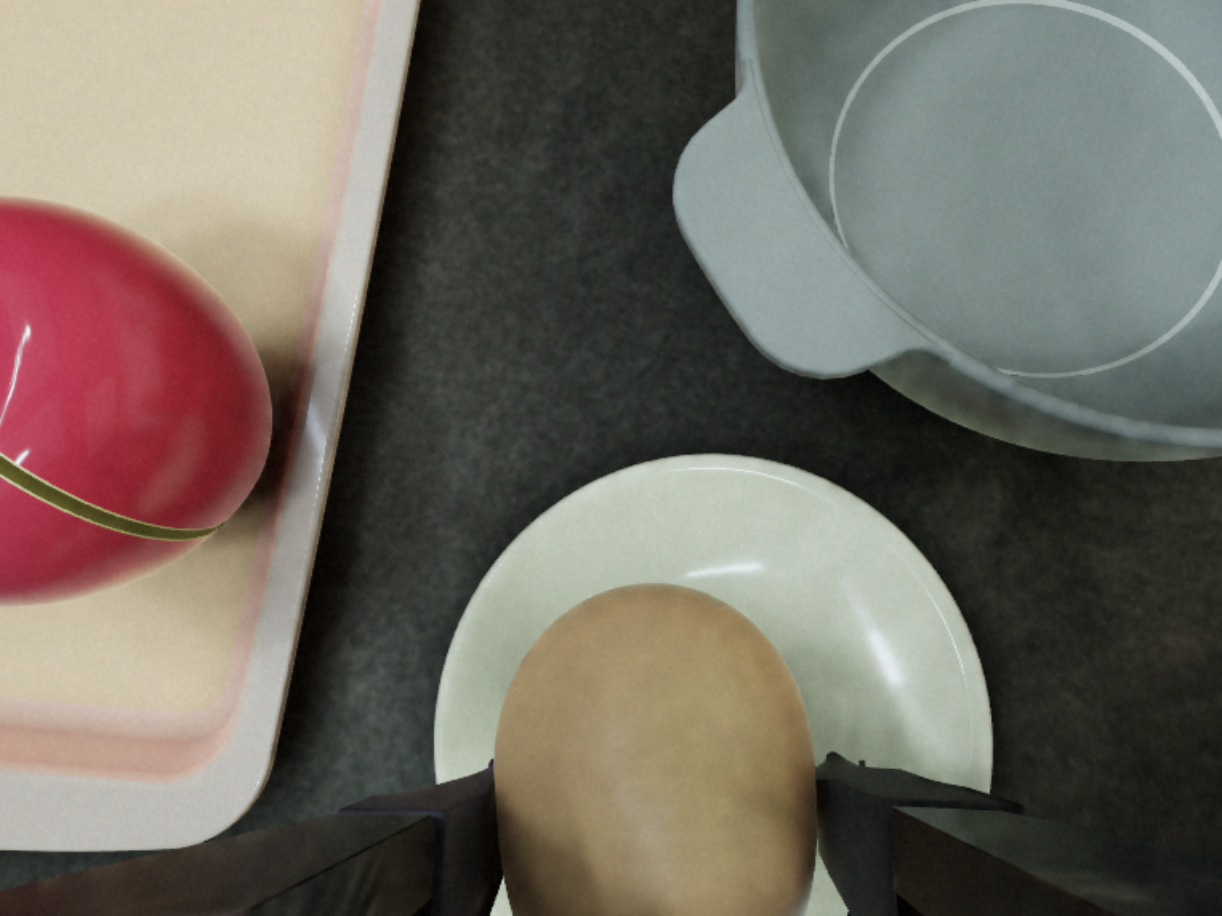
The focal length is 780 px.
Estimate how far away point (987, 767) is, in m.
0.137
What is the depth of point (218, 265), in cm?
16.1
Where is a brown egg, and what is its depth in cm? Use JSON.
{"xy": [663, 681], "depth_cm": 8.9}
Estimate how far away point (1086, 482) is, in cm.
15.6
